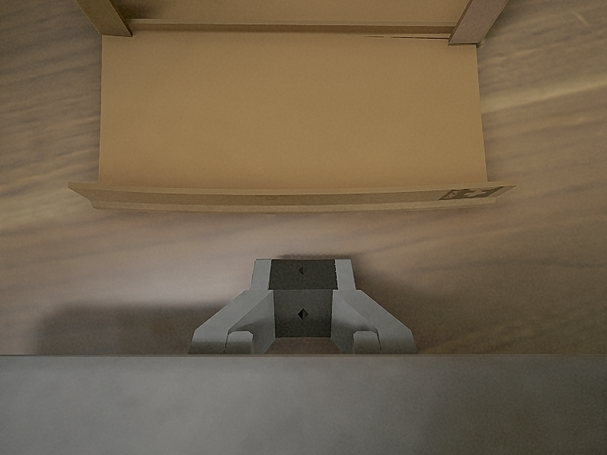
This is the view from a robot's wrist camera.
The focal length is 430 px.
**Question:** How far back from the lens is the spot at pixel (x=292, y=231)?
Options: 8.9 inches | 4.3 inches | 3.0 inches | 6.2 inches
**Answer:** 6.2 inches

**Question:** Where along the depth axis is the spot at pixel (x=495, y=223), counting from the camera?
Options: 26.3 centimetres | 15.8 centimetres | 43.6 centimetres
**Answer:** 15.8 centimetres

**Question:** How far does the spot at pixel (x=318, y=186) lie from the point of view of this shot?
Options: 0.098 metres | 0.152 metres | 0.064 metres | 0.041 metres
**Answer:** 0.152 metres

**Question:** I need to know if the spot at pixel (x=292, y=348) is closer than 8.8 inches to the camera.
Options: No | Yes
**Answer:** Yes

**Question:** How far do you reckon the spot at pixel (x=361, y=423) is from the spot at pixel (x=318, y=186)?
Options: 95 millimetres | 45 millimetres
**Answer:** 95 millimetres

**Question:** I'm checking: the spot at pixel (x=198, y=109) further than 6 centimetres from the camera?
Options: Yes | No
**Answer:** Yes

